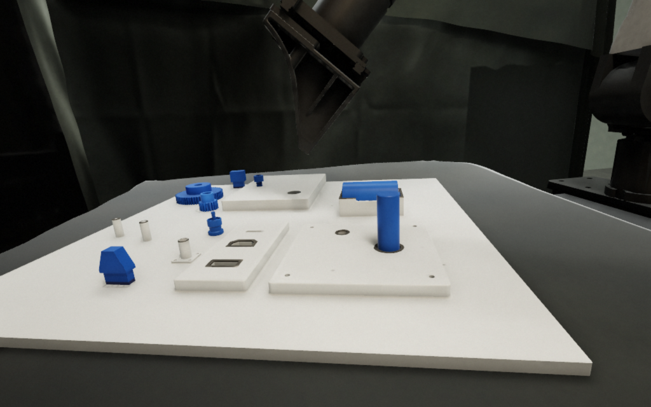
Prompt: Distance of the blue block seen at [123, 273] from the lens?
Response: About 23.3 cm

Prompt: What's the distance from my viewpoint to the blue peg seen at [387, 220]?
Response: About 23.7 cm

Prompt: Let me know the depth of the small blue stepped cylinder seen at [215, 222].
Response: About 32.0 cm

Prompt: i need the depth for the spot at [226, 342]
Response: About 17.1 cm

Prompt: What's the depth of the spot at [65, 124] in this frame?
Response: About 135.5 cm

